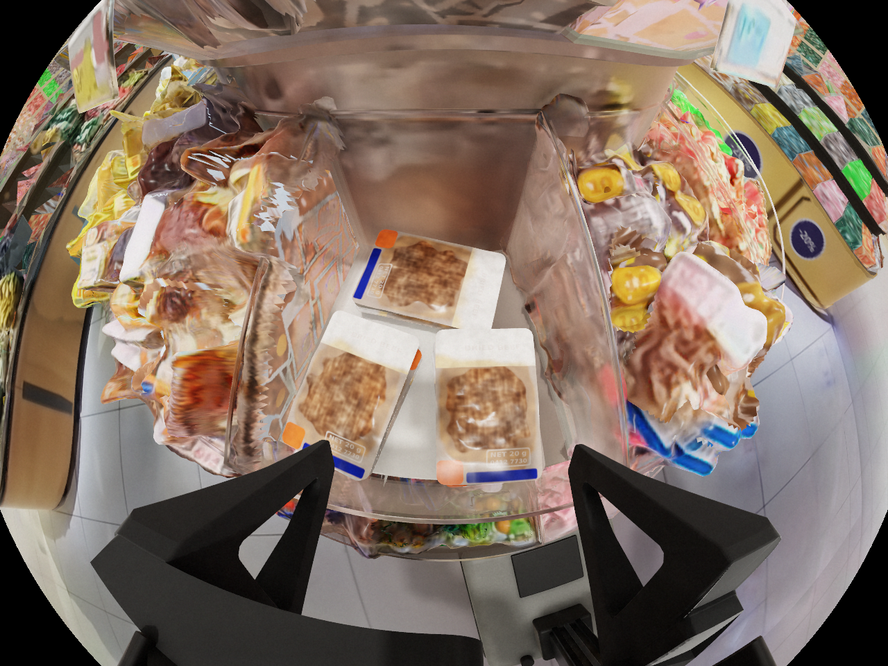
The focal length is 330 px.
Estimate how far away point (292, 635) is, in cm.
2.8
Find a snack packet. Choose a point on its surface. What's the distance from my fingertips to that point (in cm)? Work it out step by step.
Where the fingertips would meet: at (452, 460), depth: about 11.2 cm
Snack packet: at (506, 416), depth: about 23.9 cm
Ahead = object depth - fingertip depth = 23.9 - 11.2 = 12.7 cm
Right of the fingertips: about 4.4 cm
Down from the fingertips: about 1.7 cm
Straight-line distance = sqrt(ahead^2 + right^2 + down^2) = sqrt(12.7^2 + 4.4^2 + 1.7^2) = 13.5 cm
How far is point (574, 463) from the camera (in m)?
0.107
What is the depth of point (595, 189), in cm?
19.7
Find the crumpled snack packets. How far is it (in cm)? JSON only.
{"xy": [220, 218], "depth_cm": 15.7}
